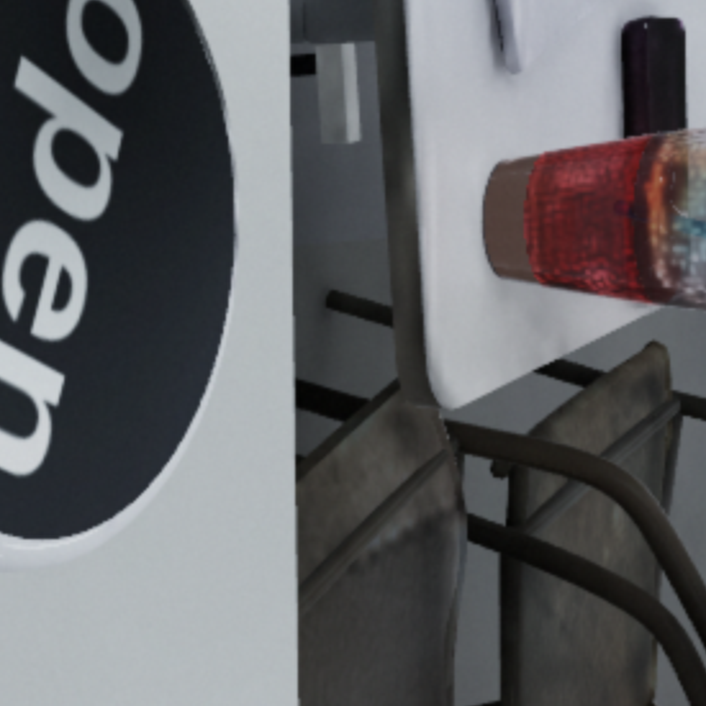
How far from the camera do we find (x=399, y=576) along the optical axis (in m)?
1.360

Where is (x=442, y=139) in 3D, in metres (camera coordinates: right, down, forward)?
(0.040, -0.096, 0.802)

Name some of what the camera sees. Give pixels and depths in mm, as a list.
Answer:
- phone (655, 103): 1014 mm

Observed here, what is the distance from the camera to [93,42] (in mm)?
94

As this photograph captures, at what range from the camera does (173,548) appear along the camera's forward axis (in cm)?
42.7

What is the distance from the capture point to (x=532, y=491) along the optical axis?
62.89 inches

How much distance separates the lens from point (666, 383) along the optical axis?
1.917m

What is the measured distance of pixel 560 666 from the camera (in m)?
1.730

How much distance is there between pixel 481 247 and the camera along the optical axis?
0.843m

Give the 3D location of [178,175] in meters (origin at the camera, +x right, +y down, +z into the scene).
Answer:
(-0.010, -0.010, 0.102)

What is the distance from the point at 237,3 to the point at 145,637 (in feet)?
0.521

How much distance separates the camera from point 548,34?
2.866 ft

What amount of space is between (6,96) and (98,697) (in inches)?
12.98
